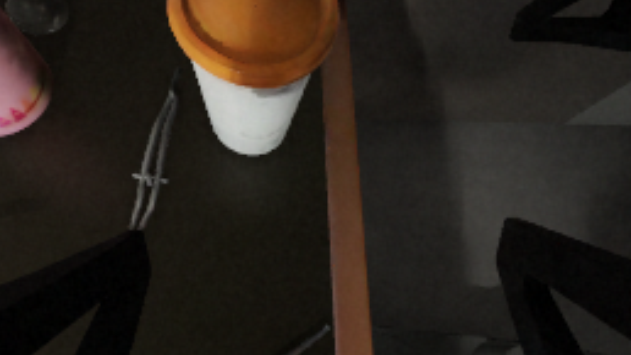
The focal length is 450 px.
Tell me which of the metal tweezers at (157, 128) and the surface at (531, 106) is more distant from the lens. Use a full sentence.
Of the pair the metal tweezers at (157, 128) and the surface at (531, 106), the one farther out is the surface at (531, 106).

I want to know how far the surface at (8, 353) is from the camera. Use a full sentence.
The camera is separated from the surface at (8, 353) by 65 mm.

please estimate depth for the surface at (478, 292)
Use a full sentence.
In camera coordinates, the surface at (478, 292) has a depth of 1109 mm.

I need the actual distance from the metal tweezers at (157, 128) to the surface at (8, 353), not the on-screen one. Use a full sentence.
The surface at (8, 353) lies at a distance from the metal tweezers at (157, 128) of about 252 mm.

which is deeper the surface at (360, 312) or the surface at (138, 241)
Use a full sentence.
Of the surface at (360, 312) and the surface at (138, 241), the camera is farther from the surface at (360, 312).

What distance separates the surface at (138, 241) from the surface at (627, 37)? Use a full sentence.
The real-world distance between the surface at (138, 241) and the surface at (627, 37) is approximately 229 mm.

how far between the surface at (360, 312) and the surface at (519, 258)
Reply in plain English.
Straight-line distance, the surface at (360, 312) to the surface at (519, 258): 200 mm.

